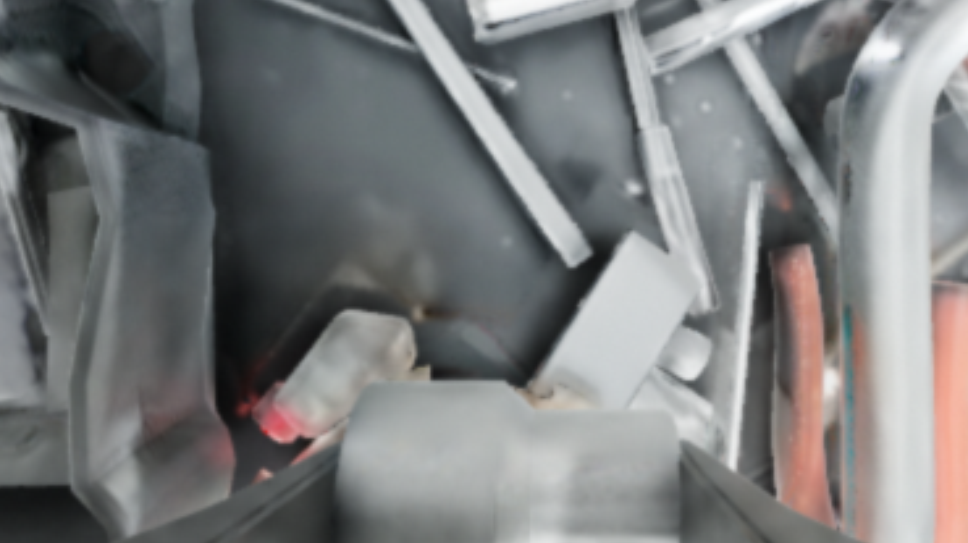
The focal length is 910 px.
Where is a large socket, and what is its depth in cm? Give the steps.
Position in the image: (447, 497)
Edges: (333, 497), (679, 497)
Size in pixels = 679 - 333 = 346 px
Real size ≈ 4.1 cm
Distance from the camera = focal length · real size / size in pixels = 910 · 4.1 / 346 = 10.8 cm
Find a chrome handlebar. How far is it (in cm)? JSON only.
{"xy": [924, 45], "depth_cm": 22.1}
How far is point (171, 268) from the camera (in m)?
0.199
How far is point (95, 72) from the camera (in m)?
0.218
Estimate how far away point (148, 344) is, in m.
0.191
